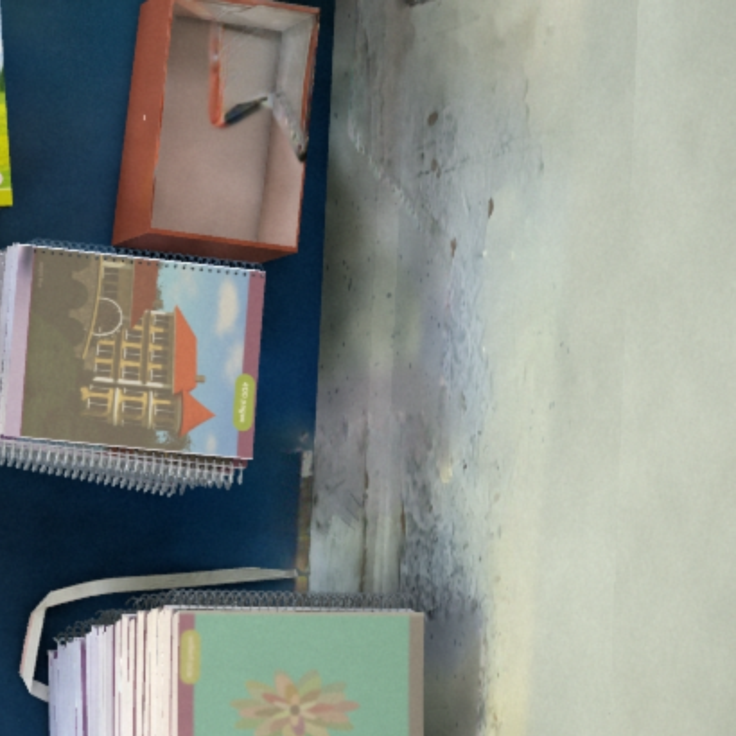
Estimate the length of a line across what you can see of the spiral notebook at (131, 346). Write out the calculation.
Actual size ≈ 29.8 cm
Opposite edges: (5, 335), (258, 359)
Size in the image = √((258 - 5)² + (359 - 335)²) = 254 px
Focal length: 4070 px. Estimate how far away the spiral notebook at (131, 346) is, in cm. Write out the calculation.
Distance from the camera = focal length × actual size / size in the image = 4070 × 29.8 / 254 = 477.5 cm
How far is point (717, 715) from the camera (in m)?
4.074
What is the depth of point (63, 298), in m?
4.519
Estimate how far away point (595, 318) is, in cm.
439.0
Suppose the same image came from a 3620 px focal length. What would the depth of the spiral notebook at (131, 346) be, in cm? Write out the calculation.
Distance from the camera = focal length × actual size / size in the image = 3620 × 29.8 / 254 = 424.7 cm
